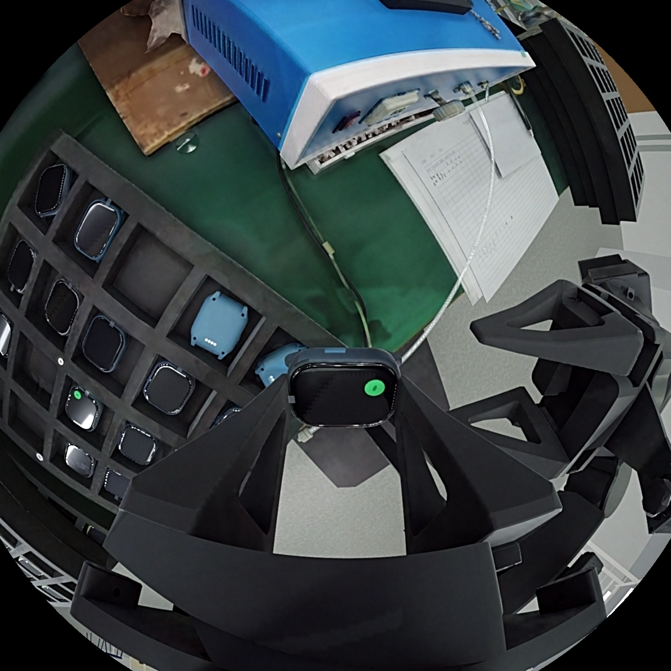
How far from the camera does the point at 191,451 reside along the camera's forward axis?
0.052 m

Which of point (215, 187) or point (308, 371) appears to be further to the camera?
point (215, 187)

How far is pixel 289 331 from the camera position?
0.674 ft

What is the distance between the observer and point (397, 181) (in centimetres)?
23.8

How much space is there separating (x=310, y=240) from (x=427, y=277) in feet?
0.432

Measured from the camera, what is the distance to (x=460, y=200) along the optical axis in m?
0.262

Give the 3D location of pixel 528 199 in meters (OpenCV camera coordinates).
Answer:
(0.290, -0.204, 0.298)

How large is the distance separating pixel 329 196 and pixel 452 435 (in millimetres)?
224

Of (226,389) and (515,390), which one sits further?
(226,389)

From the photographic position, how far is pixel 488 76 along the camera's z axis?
0.433 feet

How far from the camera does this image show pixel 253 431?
6.5 cm

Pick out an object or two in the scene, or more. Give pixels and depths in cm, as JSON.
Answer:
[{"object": "watch", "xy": [325, 383], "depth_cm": 10.2}, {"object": "white record papers", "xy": [420, 190], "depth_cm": 24.6}]

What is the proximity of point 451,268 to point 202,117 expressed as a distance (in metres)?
0.298

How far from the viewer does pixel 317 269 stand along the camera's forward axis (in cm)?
23.7

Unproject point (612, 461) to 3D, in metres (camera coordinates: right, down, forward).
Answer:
(0.456, 0.208, 0.239)

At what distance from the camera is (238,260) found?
8.41 inches

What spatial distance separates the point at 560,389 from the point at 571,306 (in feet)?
0.204
